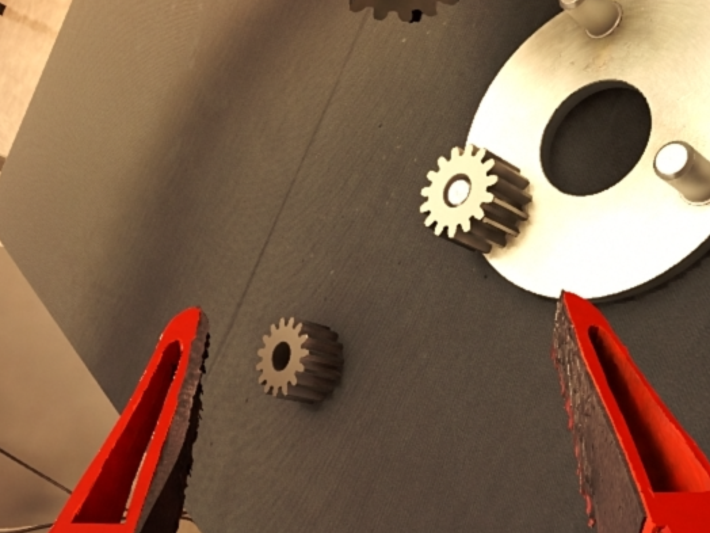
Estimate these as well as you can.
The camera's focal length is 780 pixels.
Tell me which of point (281, 195) and the silver carrier plate @ (694, 145) sits nearer to the lens.
The silver carrier plate @ (694, 145)
The silver carrier plate @ (694, 145) to point (560, 167), how far? I need it in cm.
6.3 cm
Estimate how far the silver planetary gear @ (474, 229) lies from point (281, 195) in the physical scene. I need it in cm.
19.3 cm
Please tell me the depth of the silver planetary gear @ (474, 229) as seen from the camera. I need it in cm.
32.2 cm
Is it point (400, 290) or point (560, 167) that's farther from the camera?
Point (400, 290)
Which one is deeper in the image, point (454, 385) or point (267, 201)?
Point (267, 201)
